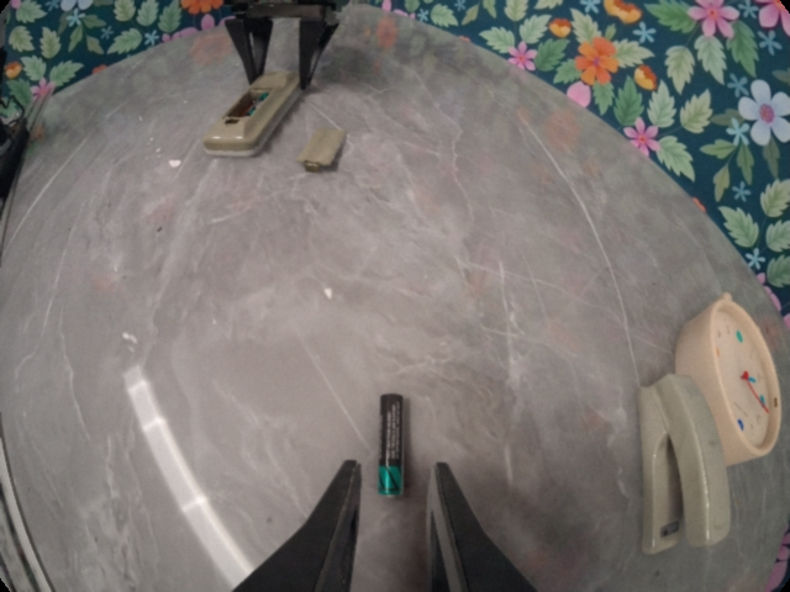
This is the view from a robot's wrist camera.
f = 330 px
gripper move toward the stapler:
0.150m to the right, 0.019m down, 0.016m forward
TCP to the beige remote control at x=277, y=83 along tool axis:
0.237m
the spot at pixel x=683, y=270 left-right offset from the jaws:
0.266m to the right
